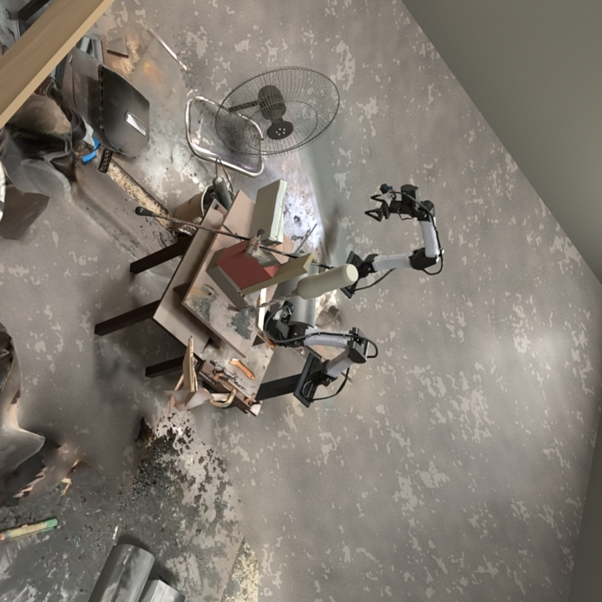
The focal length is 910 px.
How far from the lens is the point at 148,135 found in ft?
13.499

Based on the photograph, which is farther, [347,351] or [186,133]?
[186,133]

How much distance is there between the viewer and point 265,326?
345.9 cm

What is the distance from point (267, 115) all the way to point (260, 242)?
1379 mm

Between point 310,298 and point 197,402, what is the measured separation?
565 millimetres

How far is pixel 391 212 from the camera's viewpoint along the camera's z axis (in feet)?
12.682

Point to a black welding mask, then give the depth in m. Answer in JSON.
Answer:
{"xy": [114, 122], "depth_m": 3.972}

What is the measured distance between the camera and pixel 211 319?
3301mm

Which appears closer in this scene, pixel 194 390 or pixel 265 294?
pixel 194 390

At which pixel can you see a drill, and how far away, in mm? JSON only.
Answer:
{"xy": [249, 264], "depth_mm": 3232}

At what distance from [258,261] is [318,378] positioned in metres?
0.760

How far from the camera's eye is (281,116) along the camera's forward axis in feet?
14.064

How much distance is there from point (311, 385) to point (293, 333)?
14.62 inches

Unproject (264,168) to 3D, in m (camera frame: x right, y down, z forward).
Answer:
(-0.193, -0.696, 4.774)

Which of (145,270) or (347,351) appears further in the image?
(145,270)

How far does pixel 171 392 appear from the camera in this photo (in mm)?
3362

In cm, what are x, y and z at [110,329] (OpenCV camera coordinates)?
(-77.9, 11.6, 373.0)

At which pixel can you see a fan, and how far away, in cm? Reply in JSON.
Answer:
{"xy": [275, 104], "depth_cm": 438.1}

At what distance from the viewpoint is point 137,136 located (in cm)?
405.6

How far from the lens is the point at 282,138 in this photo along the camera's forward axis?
4.422 meters
